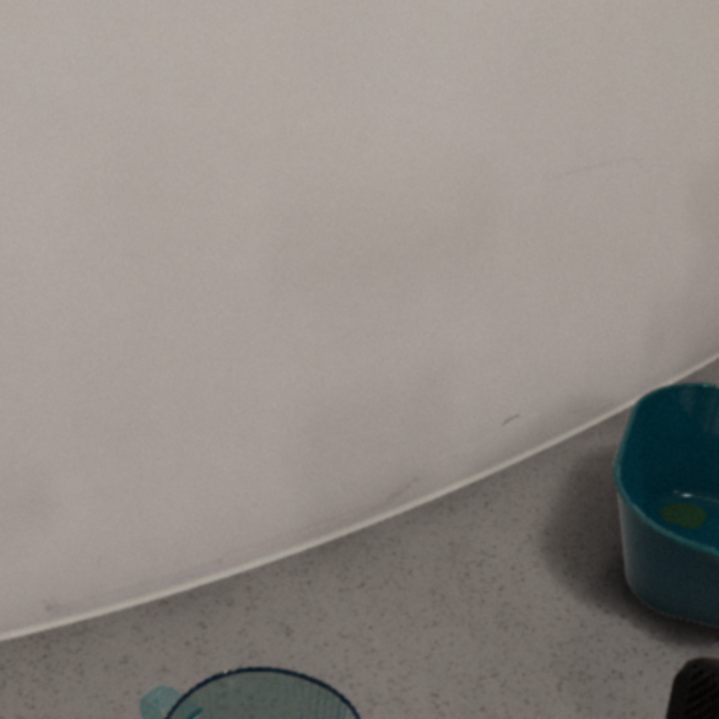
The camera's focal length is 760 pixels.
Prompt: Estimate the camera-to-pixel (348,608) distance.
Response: 19.4 inches

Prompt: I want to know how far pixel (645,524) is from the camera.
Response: 17.0 inches

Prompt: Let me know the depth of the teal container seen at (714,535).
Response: 21.4 inches

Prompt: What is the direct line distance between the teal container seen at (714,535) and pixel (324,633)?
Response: 12.0 inches

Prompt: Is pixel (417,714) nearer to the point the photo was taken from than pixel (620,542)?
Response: yes

